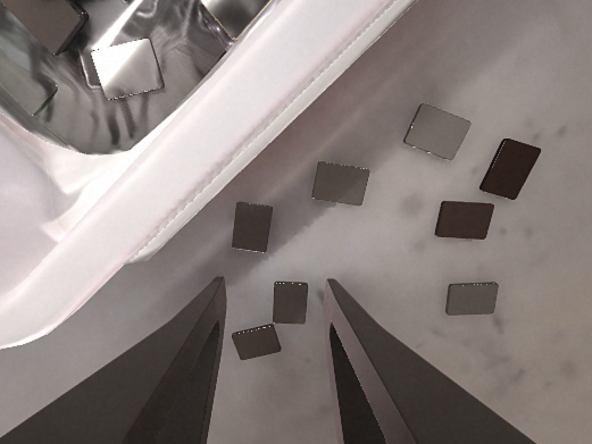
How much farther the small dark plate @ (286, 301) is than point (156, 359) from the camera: 66 mm.
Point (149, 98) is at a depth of 95 mm.
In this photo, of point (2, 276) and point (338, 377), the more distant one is point (338, 377).
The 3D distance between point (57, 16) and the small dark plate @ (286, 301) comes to 115 mm.
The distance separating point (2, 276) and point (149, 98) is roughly 62 mm.
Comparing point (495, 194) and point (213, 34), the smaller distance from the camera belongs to point (213, 34).
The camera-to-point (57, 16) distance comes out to 82 mm.
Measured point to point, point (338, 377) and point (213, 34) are 108 mm apart.
